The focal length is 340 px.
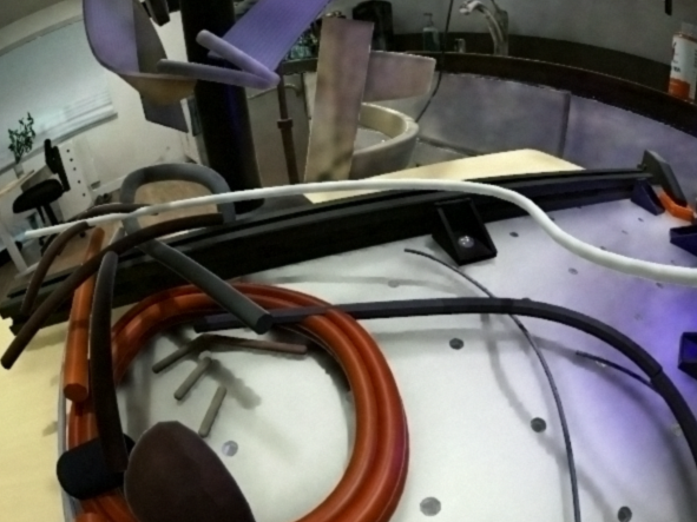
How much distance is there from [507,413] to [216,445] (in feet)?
0.28

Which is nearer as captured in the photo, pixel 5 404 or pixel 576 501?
pixel 576 501

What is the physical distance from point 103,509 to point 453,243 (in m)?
0.16

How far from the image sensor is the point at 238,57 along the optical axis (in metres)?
0.11

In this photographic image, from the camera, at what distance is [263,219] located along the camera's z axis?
151 millimetres

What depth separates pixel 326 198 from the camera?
246 millimetres

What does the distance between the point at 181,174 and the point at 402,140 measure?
0.23 metres

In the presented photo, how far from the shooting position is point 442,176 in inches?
10.82

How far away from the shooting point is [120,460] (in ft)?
0.13

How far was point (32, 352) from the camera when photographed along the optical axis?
0.12 meters

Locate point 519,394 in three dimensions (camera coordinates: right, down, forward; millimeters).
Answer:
(53, 40, 88)

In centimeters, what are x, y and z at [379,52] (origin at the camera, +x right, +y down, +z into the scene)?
(2.4, -16.4, 22.8)

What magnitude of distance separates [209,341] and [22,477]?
106 mm

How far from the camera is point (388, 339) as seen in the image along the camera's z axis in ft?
0.37

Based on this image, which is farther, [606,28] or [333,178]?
[606,28]

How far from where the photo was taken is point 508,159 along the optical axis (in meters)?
0.32

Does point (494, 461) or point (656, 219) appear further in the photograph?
point (656, 219)

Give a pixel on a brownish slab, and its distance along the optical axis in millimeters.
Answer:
(376, 78), 242 millimeters
